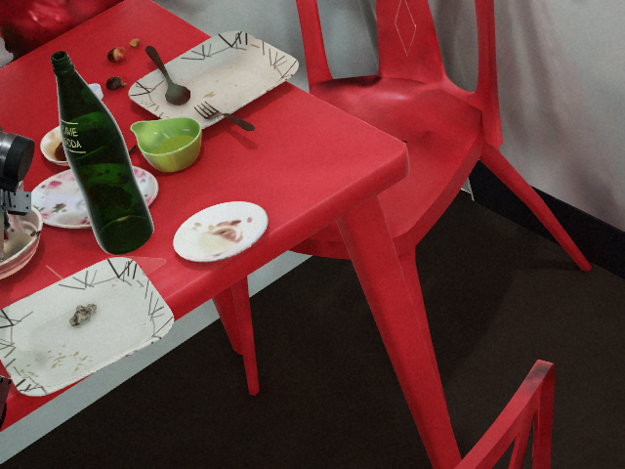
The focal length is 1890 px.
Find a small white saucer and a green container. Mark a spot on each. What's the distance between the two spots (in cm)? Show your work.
Small white saucer: pixel (232, 226), depth ≈ 245.6 cm
Green container: pixel (165, 140), depth ≈ 264.5 cm
Gap in the image plane ≈ 15.9 cm
Depth gap = 264.5 − 245.6 = 18.9 cm
Distance = √(gap in the image plane² + depth gap²) = √(15.9² + 18.9²) = 24.7 cm
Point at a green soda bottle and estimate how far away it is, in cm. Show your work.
Pixel: (91, 144)
Edge pixels: (60, 50), (131, 252)
Span in pixels = √((131 − 60)² + (252 − 50)²) = 214 px
Real span ≈ 28.6 cm
Distance = focal length × real span ÷ span in pixels = 1890 × 28.6 ÷ 214 = 252.6 cm
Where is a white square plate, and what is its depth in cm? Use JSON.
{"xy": [113, 285], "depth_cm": 240.7}
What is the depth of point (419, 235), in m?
2.885
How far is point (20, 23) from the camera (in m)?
2.984
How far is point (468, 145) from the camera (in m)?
3.004
